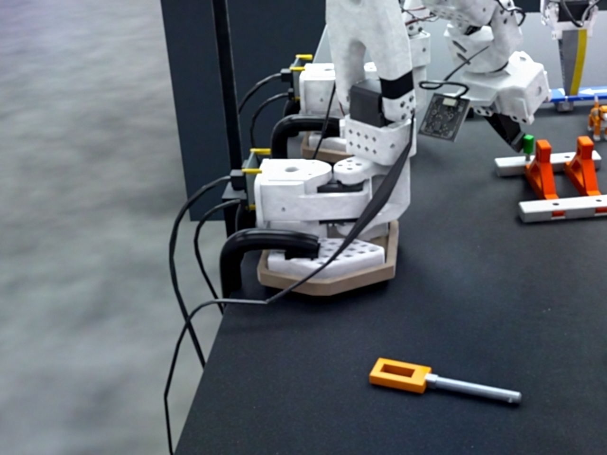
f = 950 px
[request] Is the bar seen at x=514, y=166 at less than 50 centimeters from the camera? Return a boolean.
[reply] False
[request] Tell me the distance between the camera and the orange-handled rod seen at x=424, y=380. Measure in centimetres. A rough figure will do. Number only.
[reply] 61
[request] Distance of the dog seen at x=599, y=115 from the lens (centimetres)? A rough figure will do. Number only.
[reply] 93
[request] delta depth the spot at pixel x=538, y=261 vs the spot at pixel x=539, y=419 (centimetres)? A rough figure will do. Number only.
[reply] 17
